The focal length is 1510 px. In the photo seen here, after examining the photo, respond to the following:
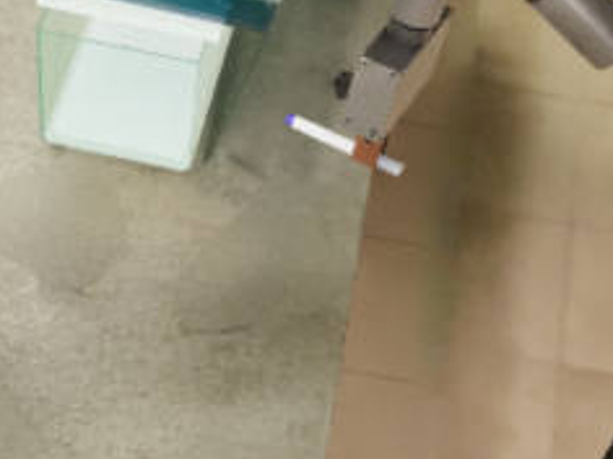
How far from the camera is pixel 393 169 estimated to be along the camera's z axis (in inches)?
60.86

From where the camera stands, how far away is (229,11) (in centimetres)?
158.0

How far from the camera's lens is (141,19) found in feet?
5.162

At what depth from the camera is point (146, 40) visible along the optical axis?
1.806m

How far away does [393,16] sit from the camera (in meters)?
1.431
